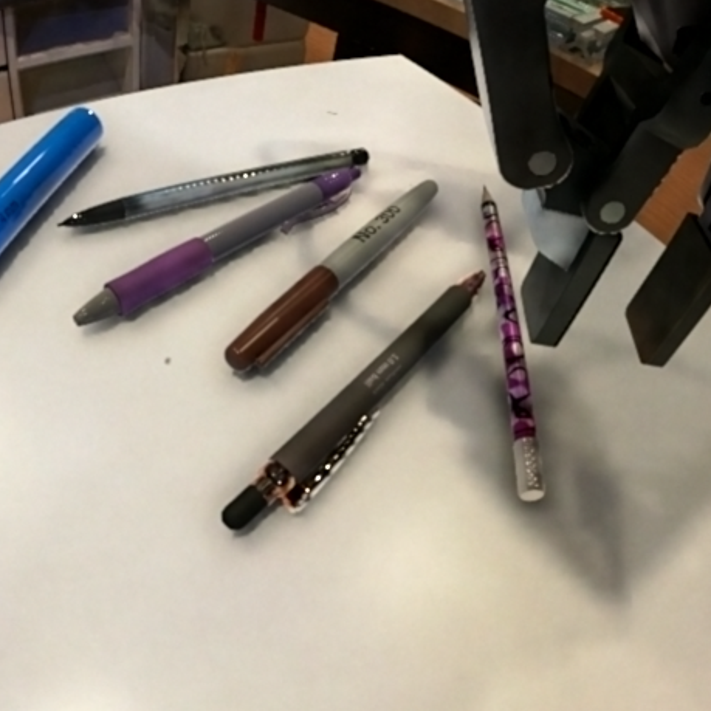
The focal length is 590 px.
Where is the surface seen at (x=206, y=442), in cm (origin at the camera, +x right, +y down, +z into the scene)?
(-4.2, 2.5, 16.5)

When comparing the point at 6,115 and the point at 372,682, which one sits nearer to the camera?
the point at 372,682

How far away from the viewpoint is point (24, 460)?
147 mm

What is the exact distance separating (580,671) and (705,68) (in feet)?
0.486

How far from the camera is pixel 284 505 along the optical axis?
0.518 feet

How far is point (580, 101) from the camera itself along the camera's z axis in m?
0.525

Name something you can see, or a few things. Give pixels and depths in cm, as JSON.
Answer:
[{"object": "thin dark grey pen", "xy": [163, 199], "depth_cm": 21.7}, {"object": "thin pencil", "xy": [511, 341], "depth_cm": 20.5}, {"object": "dark grey writing utensil", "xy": [330, 420], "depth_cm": 16.6}]

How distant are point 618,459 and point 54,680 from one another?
0.599 feet

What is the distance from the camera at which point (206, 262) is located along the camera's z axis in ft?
0.659

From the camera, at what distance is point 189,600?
13.5cm

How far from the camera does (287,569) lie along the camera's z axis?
146 millimetres

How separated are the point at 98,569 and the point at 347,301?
12.5 cm

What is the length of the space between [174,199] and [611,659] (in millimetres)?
221

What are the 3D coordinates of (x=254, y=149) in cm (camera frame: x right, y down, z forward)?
(-4.8, -9.7, 26.5)

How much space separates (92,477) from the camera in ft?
0.491

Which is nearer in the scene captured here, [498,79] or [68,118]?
[498,79]

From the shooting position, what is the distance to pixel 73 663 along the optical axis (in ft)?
0.386

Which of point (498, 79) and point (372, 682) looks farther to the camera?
point (372, 682)
